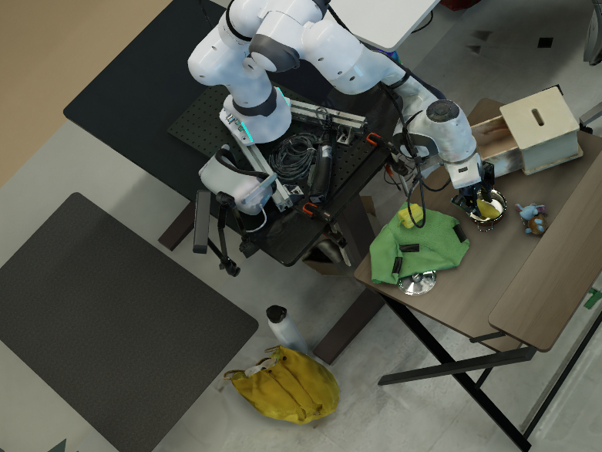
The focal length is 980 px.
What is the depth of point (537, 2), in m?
3.65
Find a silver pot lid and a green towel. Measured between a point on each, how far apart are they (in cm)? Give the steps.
Silver pot lid: pixel (415, 282), depth ≈ 241.5 cm
Green towel: pixel (426, 251), depth ≈ 244.9 cm
Gap in the image plane ≈ 8.5 cm
Depth gap = 244.9 - 241.5 = 3.4 cm
Distance = √(gap in the image plane² + depth gap²) = √(8.5² + 3.4²) = 9.2 cm
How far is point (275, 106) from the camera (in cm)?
267.2
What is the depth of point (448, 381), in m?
3.00
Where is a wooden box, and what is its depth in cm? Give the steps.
Position in the image: (549, 123)
Edges: (514, 101), (540, 170)
Size in the image = √((540 - 514)² + (170 - 101)²) = 74 px
Actual size ≈ 18.3 cm
Depth = focal length · actual size / size in the image = 980 · 18.3 / 74 = 242.4 cm
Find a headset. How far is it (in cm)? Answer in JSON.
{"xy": [249, 192], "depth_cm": 255.4}
